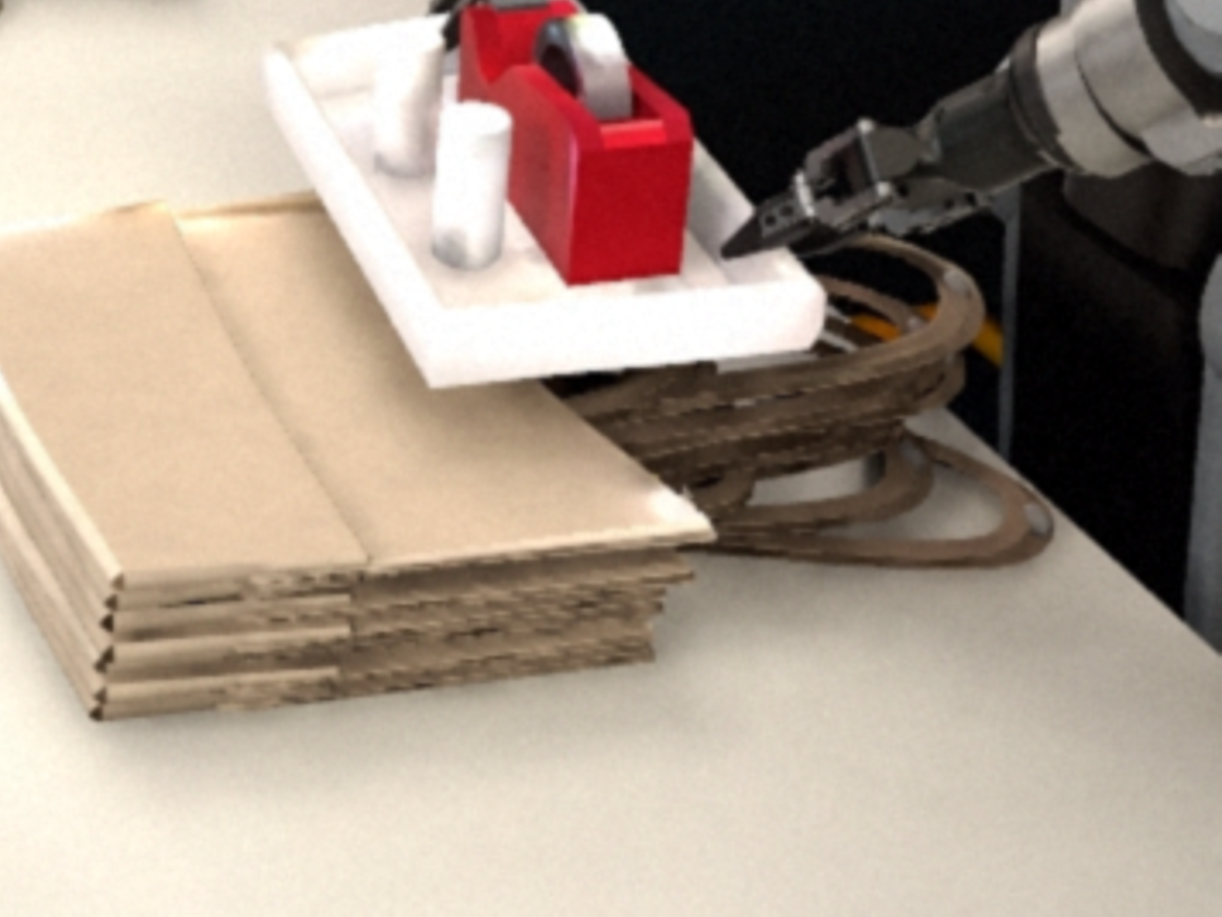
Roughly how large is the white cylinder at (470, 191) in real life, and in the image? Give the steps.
Physical size ≈ 8.4 cm
Edges: (465, 270), (476, 103)
Size in the image = √((476 − 465)² + (270 − 103)²) = 167 px
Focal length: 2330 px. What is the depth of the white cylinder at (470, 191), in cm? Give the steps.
Distance from the camera = focal length × physical size ÷ size in the image = 2330 × 8.4 ÷ 167 = 117.2 cm
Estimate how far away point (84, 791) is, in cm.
104.0
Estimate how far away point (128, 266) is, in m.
1.25
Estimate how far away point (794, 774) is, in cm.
107.6
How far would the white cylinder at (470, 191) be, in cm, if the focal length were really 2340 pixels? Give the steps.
Distance from the camera = focal length × physical size ÷ size in the image = 2340 × 8.4 ÷ 167 = 117.7 cm
